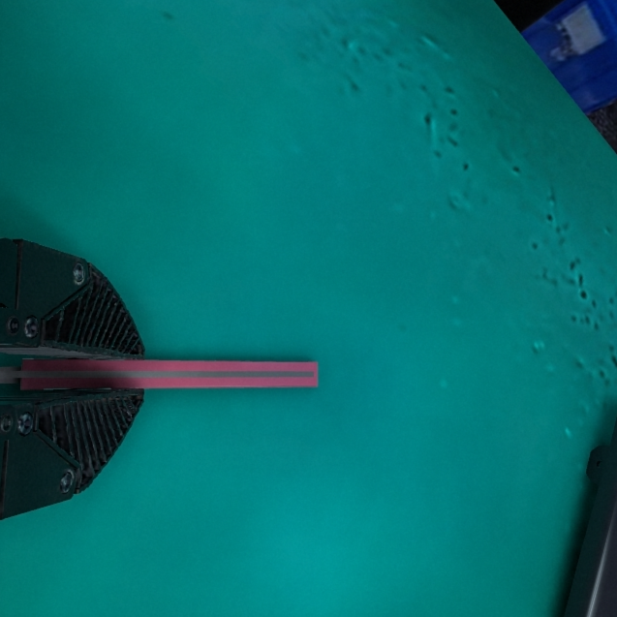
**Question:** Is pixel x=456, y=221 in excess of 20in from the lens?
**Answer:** no

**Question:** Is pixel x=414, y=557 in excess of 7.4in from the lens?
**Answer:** yes

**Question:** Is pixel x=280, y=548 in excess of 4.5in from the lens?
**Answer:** yes

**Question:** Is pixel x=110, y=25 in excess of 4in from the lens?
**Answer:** yes

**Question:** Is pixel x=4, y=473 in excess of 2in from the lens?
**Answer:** yes

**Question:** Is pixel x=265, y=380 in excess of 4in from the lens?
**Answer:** yes

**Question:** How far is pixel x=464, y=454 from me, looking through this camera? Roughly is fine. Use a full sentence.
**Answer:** As far as I can tell, pixel x=464, y=454 is 10in from the camera.

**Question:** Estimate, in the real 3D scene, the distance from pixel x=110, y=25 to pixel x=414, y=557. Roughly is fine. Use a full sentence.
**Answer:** Taking depth into account, pixel x=110, y=25 and pixel x=414, y=557 are 10in apart.

